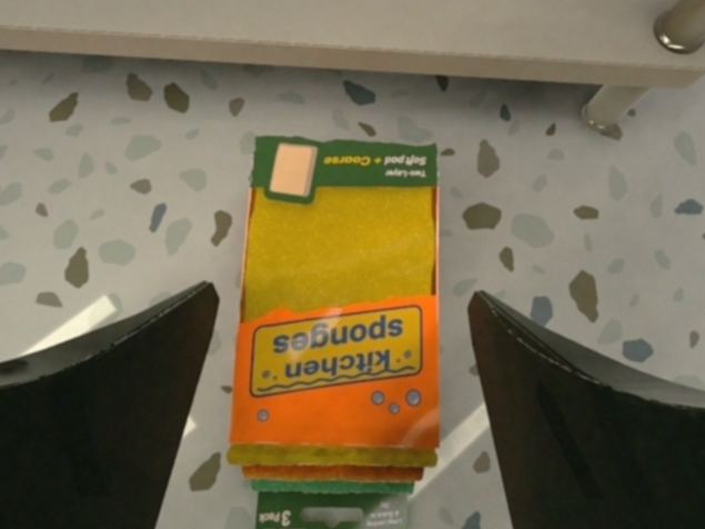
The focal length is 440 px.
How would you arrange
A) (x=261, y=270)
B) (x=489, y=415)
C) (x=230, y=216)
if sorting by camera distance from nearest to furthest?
(x=489, y=415)
(x=261, y=270)
(x=230, y=216)

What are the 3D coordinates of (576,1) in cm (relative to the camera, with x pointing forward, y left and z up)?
(18.6, -9.8, 11.5)

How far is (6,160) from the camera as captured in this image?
24.5 centimetres

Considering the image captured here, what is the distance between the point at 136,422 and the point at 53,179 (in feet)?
0.644

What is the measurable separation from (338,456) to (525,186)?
0.174 metres

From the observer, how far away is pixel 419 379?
0.486 ft

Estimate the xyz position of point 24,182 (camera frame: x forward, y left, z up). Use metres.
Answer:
(0.242, 0.174, 0.043)

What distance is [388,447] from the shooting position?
0.144 m

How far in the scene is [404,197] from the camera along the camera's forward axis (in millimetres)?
167

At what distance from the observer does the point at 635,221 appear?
233mm

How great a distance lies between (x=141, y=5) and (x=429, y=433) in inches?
8.04

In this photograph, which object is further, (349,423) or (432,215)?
(432,215)

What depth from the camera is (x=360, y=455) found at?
0.467 feet

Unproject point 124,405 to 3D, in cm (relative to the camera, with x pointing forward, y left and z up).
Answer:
(9.7, 4.8, -3.0)

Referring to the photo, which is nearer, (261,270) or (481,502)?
(261,270)

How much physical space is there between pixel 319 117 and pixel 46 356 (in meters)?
0.197

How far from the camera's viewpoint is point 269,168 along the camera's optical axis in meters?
0.168

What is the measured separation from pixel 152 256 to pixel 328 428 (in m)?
0.141

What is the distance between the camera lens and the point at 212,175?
242mm

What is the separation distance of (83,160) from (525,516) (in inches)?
10.29

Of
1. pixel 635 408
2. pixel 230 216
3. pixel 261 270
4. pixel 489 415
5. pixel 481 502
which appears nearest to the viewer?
pixel 635 408

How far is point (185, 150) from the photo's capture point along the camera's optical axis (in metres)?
0.245

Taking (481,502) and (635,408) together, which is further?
(481,502)
